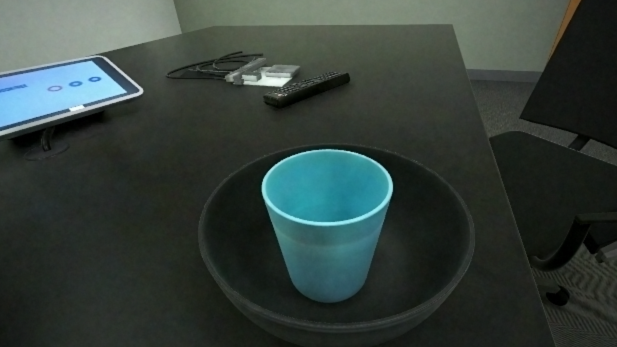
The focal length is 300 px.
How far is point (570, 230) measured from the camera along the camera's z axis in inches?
17.15

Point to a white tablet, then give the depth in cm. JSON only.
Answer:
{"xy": [31, 109], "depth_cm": 45.9}

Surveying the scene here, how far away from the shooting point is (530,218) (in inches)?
26.20

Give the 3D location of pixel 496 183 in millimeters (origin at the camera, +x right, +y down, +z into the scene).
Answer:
(201, 11, 317)

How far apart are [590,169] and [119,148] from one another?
1.12 meters

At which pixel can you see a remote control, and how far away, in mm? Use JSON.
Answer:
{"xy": [339, 77], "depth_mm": 620}

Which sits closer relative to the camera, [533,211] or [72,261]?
[72,261]

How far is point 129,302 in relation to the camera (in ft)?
0.71

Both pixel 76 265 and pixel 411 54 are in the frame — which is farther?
pixel 411 54

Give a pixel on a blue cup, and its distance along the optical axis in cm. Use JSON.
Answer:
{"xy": [310, 212], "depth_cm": 22.9}

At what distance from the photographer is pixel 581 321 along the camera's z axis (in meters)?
0.92

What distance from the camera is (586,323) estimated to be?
0.91 metres

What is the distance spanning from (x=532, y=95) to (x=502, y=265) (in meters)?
1.07

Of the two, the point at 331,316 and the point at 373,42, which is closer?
the point at 331,316

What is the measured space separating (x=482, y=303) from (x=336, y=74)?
519 millimetres

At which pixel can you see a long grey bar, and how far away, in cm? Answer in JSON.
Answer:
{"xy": [238, 75], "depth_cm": 68.7}

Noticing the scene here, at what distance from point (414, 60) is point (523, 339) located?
739mm

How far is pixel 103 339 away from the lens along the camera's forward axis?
195 mm

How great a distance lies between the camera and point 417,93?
1.861ft

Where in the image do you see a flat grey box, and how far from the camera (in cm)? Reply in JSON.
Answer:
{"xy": [282, 72], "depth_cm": 68.8}

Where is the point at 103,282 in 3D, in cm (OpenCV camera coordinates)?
(-16.1, 8.6, 23.3)

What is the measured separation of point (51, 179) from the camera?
0.37m
